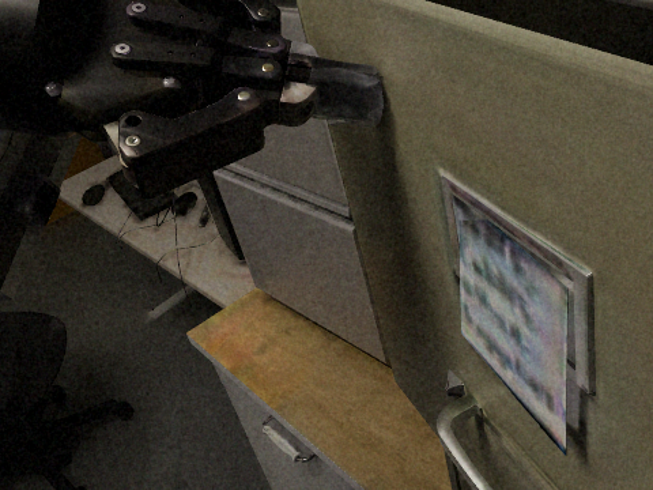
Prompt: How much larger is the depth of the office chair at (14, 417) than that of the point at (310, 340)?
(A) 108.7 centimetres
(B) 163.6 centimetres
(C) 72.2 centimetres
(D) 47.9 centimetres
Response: (C)

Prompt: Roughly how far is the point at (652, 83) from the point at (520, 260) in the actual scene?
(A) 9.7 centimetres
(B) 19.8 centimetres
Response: (A)

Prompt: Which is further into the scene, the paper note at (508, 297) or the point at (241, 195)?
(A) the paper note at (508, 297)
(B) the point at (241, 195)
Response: (B)

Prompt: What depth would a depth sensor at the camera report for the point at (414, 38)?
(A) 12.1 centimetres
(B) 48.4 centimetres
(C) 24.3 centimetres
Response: (C)

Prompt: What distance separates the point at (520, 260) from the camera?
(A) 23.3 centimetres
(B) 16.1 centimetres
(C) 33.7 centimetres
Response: (A)

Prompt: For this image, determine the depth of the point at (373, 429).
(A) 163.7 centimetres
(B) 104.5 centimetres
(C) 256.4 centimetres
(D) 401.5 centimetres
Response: (B)

